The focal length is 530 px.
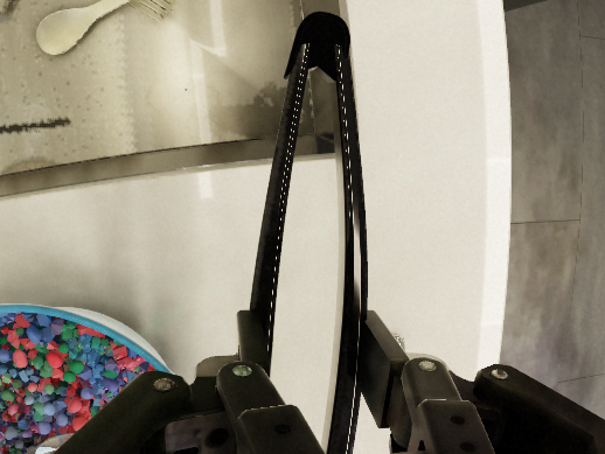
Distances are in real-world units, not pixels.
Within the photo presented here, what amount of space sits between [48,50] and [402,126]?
0.983 ft

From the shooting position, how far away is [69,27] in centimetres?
38.7

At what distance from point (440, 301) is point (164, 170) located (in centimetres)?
17.0

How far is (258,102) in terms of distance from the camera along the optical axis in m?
0.42

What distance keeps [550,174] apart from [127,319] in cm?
118.5

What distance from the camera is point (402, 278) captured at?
0.941 ft

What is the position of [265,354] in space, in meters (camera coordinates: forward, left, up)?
(0.133, 0.009, -0.033)

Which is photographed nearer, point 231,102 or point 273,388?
point 273,388

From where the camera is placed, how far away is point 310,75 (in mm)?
417

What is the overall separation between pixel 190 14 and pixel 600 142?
3.838 feet

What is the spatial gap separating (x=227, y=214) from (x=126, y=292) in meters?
0.07

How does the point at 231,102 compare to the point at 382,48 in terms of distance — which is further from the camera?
the point at 231,102

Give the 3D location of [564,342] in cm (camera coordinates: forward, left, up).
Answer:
(132.6, -73.7, -29.5)

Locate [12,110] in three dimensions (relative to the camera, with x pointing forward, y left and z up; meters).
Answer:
(0.397, 0.243, 0.107)

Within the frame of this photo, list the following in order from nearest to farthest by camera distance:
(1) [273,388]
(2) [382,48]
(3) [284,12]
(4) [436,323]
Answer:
(1) [273,388] → (2) [382,48] → (4) [436,323] → (3) [284,12]

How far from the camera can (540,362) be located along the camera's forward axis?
52.40 inches

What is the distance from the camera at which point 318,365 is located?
29.4 centimetres

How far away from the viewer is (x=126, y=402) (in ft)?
0.33

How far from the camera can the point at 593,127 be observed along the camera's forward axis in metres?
1.19

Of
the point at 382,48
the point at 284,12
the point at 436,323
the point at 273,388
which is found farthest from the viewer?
the point at 284,12

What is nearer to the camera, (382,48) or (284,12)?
(382,48)

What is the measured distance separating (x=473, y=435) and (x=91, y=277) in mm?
229

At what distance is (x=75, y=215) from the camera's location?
10.16 inches
